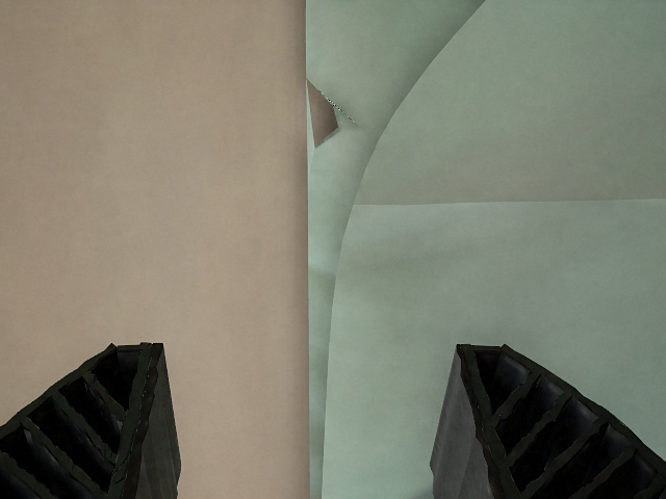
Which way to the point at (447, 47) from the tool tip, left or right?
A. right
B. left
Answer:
A. right
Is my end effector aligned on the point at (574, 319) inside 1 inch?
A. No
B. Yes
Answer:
A. No
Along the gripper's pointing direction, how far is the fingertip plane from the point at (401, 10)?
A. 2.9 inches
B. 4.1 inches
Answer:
A. 2.9 inches
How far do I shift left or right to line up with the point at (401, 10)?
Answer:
0.7 inches right
